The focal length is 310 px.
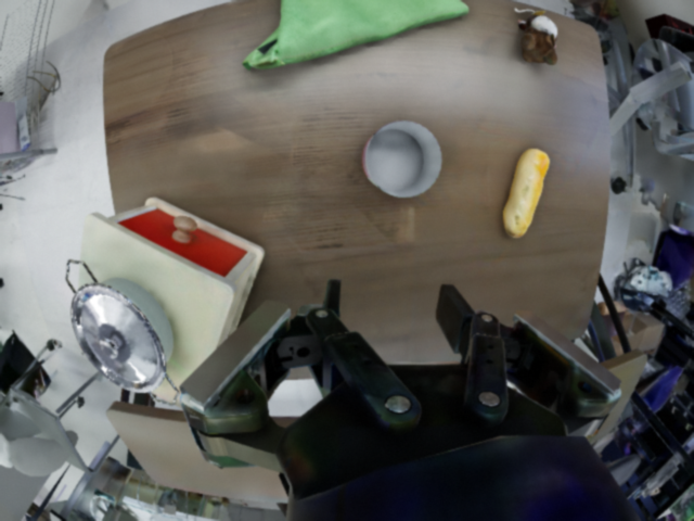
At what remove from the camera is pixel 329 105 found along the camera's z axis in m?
0.271

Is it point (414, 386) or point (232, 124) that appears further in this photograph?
point (232, 124)

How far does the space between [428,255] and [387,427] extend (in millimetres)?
269

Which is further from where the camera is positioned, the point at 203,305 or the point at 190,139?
the point at 190,139

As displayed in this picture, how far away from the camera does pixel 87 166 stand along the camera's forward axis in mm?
922

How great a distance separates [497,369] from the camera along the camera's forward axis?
8.3 centimetres

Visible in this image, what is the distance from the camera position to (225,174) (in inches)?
11.34

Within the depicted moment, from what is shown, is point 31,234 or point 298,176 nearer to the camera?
point 298,176

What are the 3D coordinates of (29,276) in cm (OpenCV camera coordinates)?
(-176.4, 8.7, 106.5)

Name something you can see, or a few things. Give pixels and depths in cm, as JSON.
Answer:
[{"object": "metal pot lid", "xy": [108, 322], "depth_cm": 18.1}, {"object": "yellow bread roll", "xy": [516, 217], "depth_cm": 28.7}]

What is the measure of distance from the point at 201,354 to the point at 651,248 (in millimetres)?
1920

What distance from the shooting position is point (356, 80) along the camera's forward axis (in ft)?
0.864

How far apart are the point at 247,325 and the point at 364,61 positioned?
271mm

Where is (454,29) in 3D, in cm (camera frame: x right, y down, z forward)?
(11.2, -23.9, 24.4)

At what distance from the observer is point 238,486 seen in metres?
0.266

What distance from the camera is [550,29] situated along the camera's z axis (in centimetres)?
20.6

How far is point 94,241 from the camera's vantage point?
0.193 m

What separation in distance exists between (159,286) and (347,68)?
25.5cm
